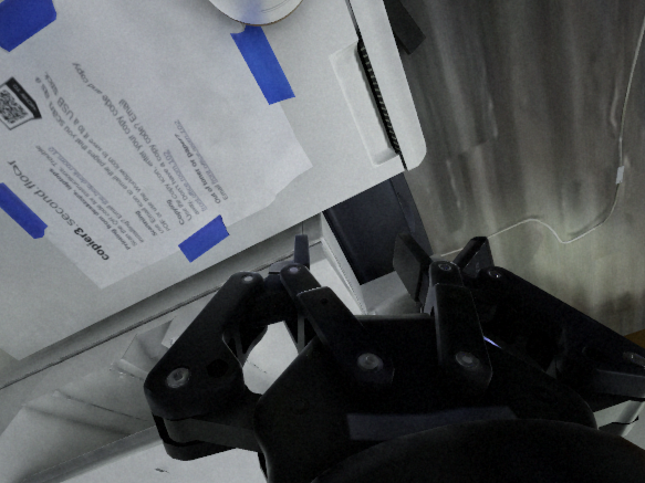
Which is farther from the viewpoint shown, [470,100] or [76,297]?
[470,100]

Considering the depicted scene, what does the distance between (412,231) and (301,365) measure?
0.51 metres

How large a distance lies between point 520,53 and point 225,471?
5.012ft

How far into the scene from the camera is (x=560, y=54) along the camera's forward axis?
1151 mm

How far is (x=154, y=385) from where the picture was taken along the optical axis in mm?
70

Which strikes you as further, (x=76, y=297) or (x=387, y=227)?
(x=387, y=227)

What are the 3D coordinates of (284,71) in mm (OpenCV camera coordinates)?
(-32, -144, 248)

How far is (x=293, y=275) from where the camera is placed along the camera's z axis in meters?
0.12

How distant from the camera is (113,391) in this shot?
0.32m

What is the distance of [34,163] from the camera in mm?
264

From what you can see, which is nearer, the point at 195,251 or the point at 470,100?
the point at 195,251

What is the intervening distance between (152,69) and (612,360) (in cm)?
32.2

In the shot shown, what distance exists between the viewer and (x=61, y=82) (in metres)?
0.24

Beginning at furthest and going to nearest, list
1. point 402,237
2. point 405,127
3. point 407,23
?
point 407,23
point 405,127
point 402,237

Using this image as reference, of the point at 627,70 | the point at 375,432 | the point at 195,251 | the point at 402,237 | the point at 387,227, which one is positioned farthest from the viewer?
the point at 627,70

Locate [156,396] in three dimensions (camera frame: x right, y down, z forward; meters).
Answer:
(-0.040, 0.037, 0.068)

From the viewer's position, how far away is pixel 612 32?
1.13 m

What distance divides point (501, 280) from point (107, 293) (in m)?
0.39

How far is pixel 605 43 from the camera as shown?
1.15 metres

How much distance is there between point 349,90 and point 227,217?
0.564 feet

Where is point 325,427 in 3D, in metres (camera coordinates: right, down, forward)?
(0.001, 0.042, 0.065)

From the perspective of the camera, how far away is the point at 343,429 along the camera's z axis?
64mm

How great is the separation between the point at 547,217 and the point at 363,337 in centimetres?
178.3
